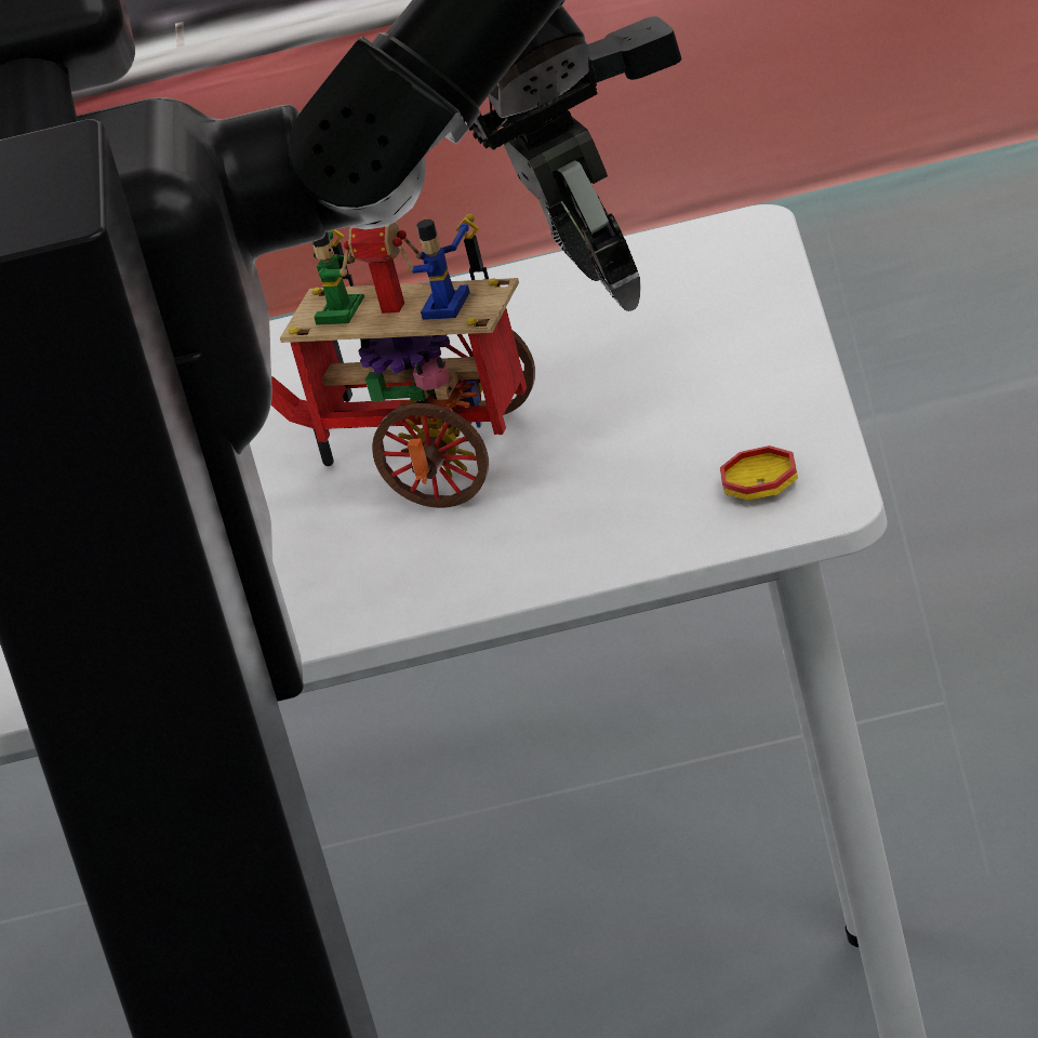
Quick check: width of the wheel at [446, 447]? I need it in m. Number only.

0.10

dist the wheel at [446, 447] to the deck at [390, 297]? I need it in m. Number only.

0.13

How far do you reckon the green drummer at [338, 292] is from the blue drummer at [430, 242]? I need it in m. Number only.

0.10

